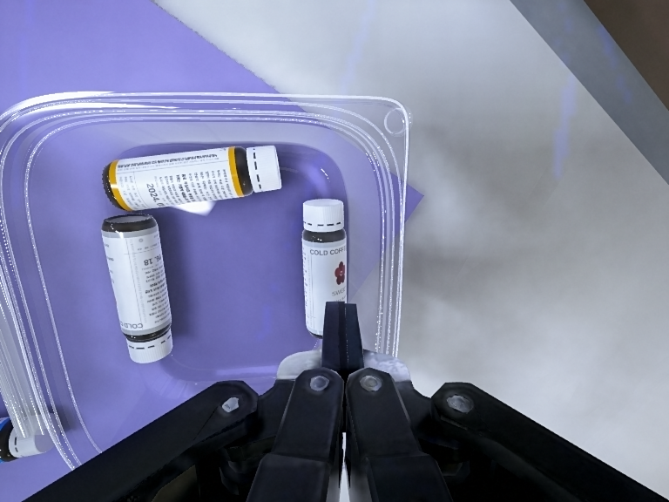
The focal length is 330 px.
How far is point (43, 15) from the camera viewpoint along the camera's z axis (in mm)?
143

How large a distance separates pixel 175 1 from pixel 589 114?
0.233 metres

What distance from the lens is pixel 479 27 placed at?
0.172m

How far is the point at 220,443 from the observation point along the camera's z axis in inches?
2.50

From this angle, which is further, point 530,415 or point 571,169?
point 530,415

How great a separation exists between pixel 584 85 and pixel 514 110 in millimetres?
44

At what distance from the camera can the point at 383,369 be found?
88 millimetres

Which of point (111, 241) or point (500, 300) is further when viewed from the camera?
point (500, 300)

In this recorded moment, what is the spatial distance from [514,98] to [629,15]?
1114 mm

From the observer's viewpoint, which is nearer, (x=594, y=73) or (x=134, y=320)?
(x=134, y=320)

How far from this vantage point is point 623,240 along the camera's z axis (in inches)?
9.00

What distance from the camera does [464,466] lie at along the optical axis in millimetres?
74

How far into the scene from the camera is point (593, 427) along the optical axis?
0.288 m

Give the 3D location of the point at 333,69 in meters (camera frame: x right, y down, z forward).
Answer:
(-0.001, -0.094, 0.169)

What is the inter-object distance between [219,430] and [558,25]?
244 millimetres

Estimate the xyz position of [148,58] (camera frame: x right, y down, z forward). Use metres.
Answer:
(-0.088, -0.090, 0.154)

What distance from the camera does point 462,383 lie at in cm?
7.6

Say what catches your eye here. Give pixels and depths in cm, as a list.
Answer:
- white bottle (333, 283): 17.6 cm
